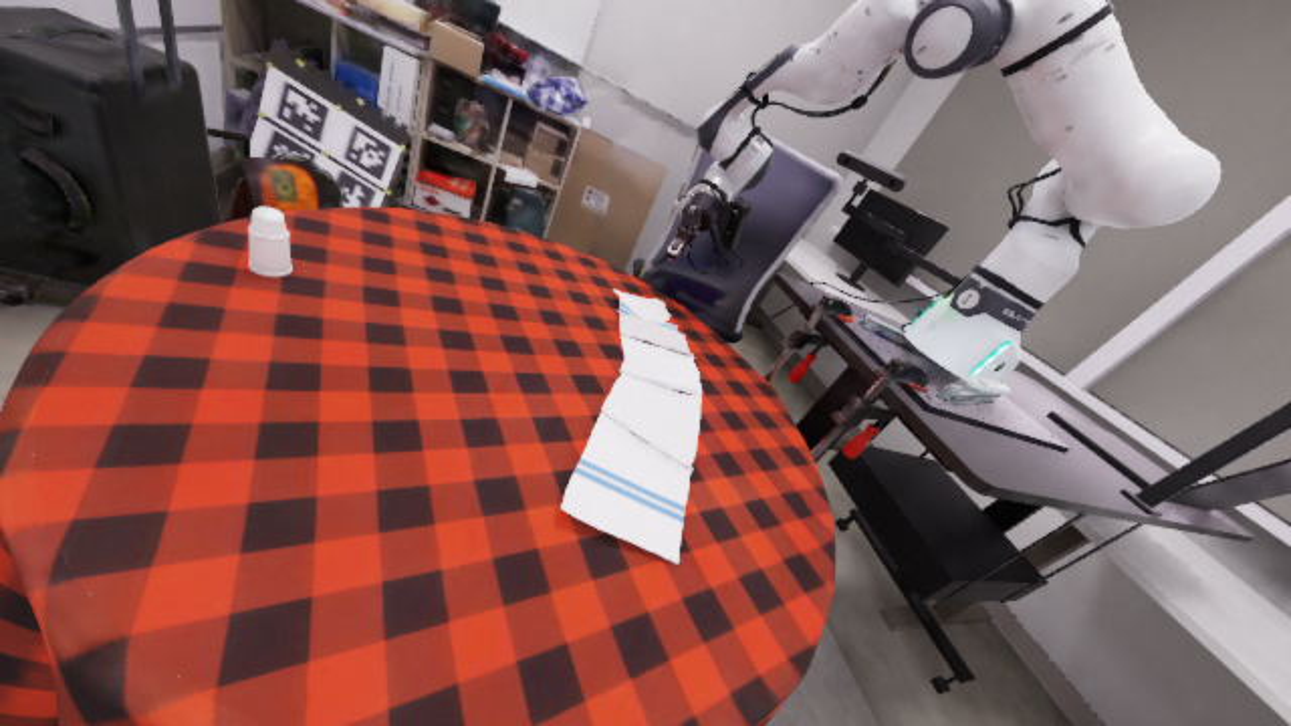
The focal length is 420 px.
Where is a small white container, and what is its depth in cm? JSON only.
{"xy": [271, 247], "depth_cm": 48.2}
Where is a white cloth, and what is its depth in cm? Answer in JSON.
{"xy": [628, 448], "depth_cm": 50.8}
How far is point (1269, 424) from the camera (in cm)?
66.0
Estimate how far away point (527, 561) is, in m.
0.369
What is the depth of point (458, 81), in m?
2.020
